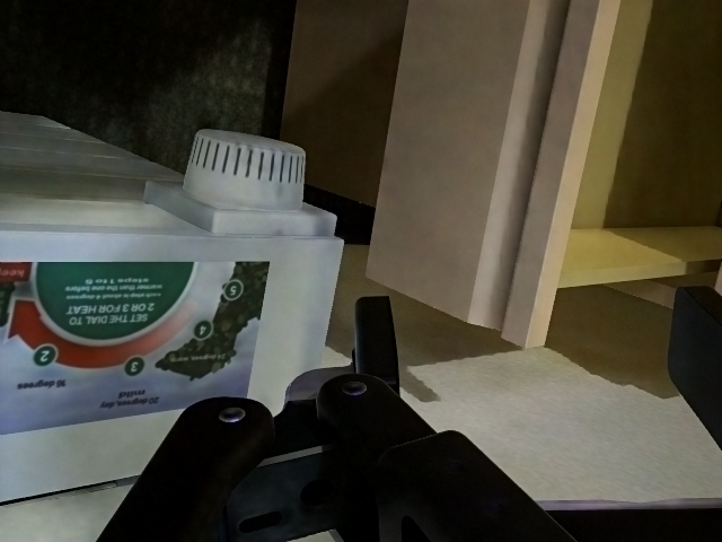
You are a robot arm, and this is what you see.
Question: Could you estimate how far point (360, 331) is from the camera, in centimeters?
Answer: It's 14.8 centimeters away.

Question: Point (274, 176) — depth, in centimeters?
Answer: Approximately 40.2 centimeters.

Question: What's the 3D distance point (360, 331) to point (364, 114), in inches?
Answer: Looks like 30.2 inches.

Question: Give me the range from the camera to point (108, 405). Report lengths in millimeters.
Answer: Roughly 363 millimeters from the viewpoint.

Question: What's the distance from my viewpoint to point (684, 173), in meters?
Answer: 0.805 meters, roughly.

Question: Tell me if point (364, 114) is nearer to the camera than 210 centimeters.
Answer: yes

